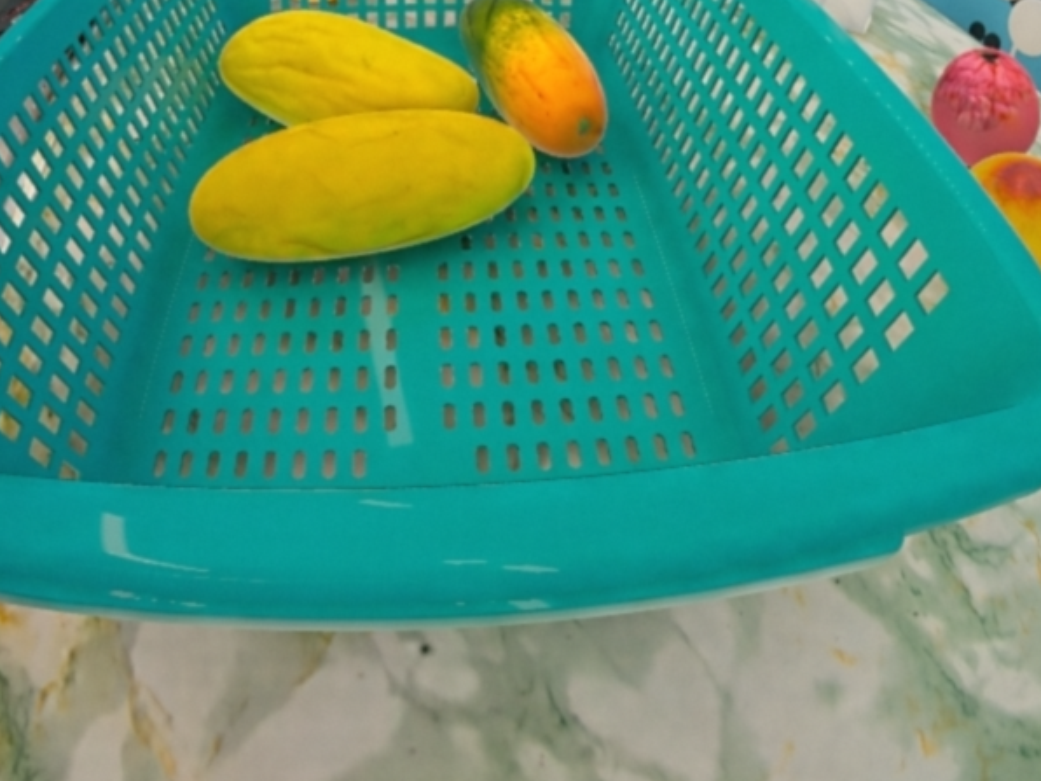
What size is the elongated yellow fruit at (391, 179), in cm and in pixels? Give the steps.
Physical span ≈ 12.2 cm
Endpoints: (190, 208), (534, 159)
Span in pixels = sqrt((534 - 190)^2 + (208 - 159)^2) = 347 px
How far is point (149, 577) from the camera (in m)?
0.07
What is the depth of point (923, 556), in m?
0.18
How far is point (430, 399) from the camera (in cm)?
20.7
